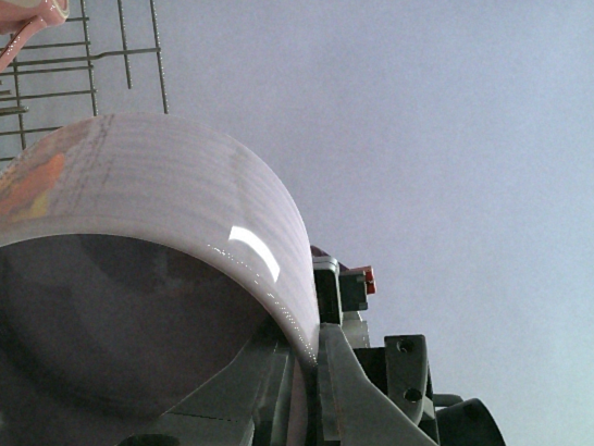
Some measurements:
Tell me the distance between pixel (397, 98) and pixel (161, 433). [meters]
0.812m

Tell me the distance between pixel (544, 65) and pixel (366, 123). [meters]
0.280m

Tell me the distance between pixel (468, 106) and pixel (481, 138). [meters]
0.049m

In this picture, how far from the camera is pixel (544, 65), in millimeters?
884mm

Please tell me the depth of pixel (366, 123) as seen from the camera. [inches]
33.1in

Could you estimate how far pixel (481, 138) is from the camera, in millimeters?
860mm

